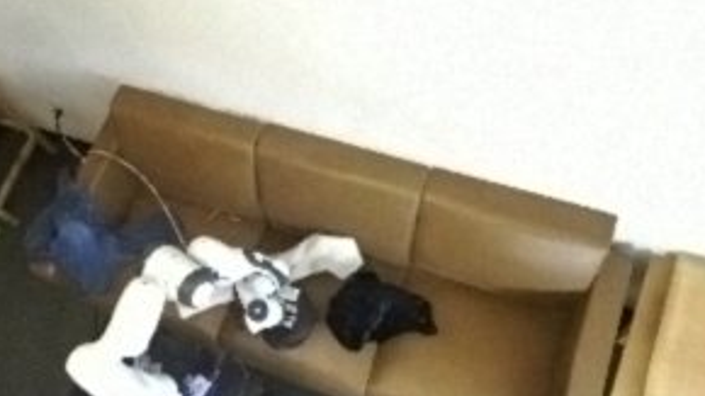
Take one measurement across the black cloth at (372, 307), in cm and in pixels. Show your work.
Physical size ≈ 35.5 cm
Edge pixels: (326, 318), (422, 296)
Apparent size = √((422 − 326)² + (318 − 296)²) = 98 px
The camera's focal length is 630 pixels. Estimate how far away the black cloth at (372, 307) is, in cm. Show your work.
Depth = focal length × physical size / apparent size = 630 × 35.5 / 98 = 228.2 cm
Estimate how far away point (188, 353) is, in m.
2.063
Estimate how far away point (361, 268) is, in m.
2.389
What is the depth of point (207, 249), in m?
1.649
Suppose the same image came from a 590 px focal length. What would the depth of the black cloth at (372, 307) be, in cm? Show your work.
Depth = focal length × physical size / apparent size = 590 × 35.5 / 98 = 213.7 cm
